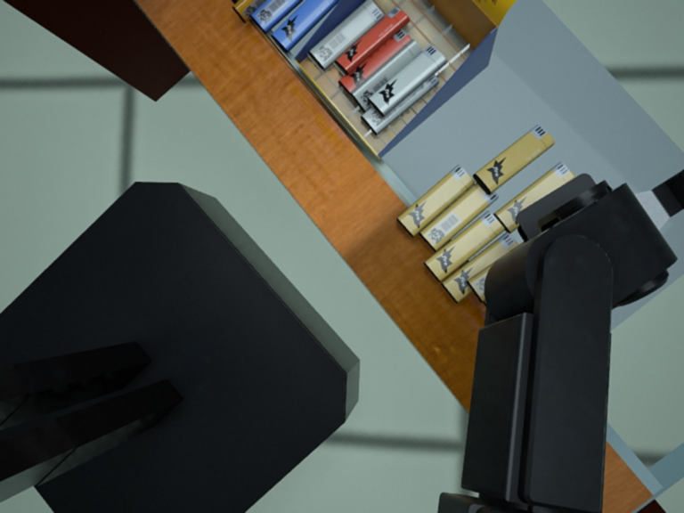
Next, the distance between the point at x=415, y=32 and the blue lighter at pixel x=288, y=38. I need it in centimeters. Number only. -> 12.8
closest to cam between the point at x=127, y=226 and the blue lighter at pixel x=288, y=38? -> blue lighter at pixel x=288, y=38
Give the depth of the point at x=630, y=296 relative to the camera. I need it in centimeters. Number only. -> 38.4
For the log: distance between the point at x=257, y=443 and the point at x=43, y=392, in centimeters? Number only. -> 41.5
